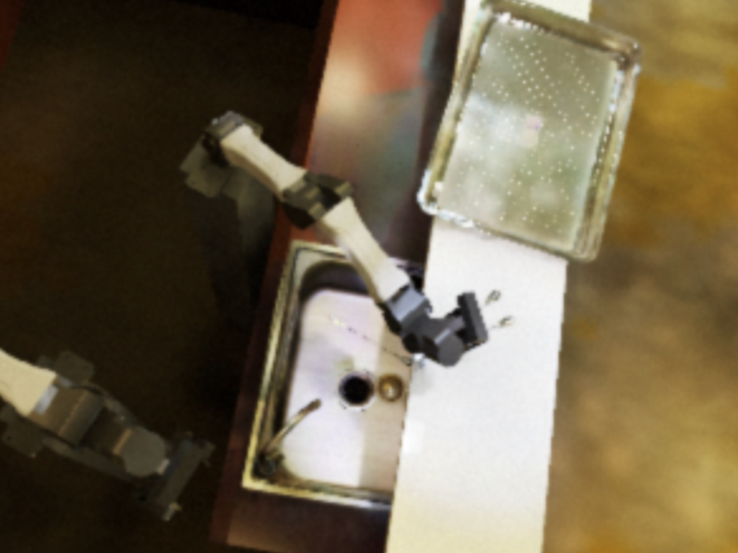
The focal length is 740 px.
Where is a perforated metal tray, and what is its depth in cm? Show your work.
Location: (572, 180)
Endpoints: (450, 98), (619, 153)
Span in the image = sqrt((619 - 450)^2 + (153 - 98)^2) = 178 px
True span: about 39.2 cm
Depth = focal length * true span / span in the image = 740 * 39.2 / 178 = 163.0 cm
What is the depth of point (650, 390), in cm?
260.1
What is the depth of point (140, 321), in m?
2.465
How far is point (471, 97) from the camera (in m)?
1.664
